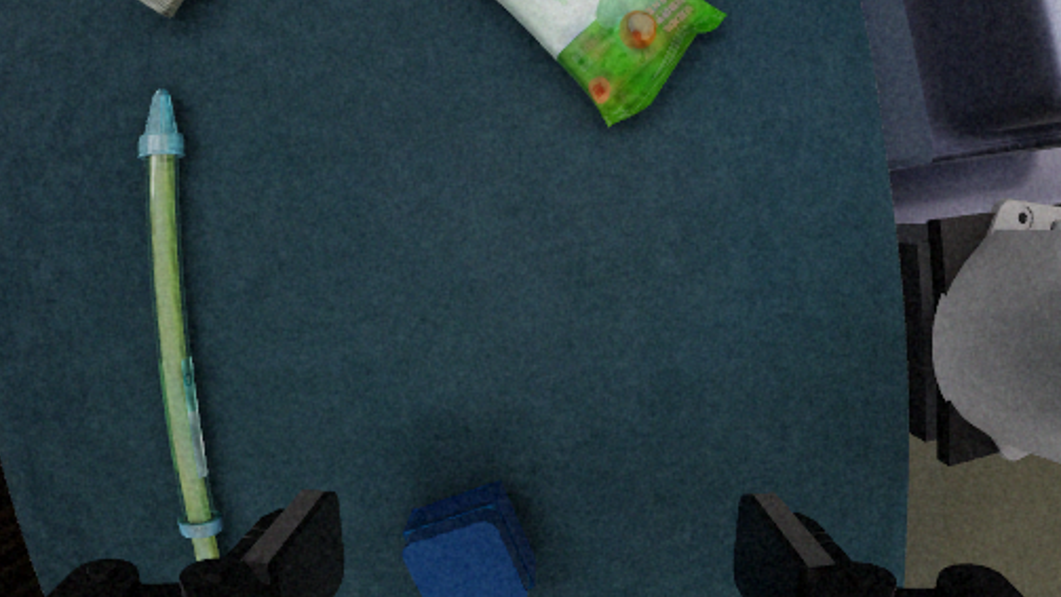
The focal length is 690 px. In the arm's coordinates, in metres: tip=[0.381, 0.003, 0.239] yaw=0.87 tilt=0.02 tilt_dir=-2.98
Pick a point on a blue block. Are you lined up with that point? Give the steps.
Blue block: pixel (473, 534)
Going straight down, the gripper lands at: (546, 336)
Error right in the picture ≈ -0.039 m
Error up in the picture ≈ -0.105 m
Picture right, in the arm's axes = (cos(yaw), sin(yaw)) = (cos(0.87), sin(0.87)) = (0.645, 0.764)
Picture up, in the arm's axes = (-sin(yaw), cos(yaw)) = (-0.764, 0.645)
Move = error right × picture right + error up × picture up = -0.039 × (0.645, 0.764) + (-0.105) × (-0.764, 0.645) = (0.055, -0.098) m
Goal = tip + move = (0.381, 0.003) + (0.055, -0.098) = (0.436, -0.095) m
Distance to move = √(0.055² + (-0.098)²) = 0.112 m
Lined up (within 0.02 m)? 0.112 ≥ 0.02, so no
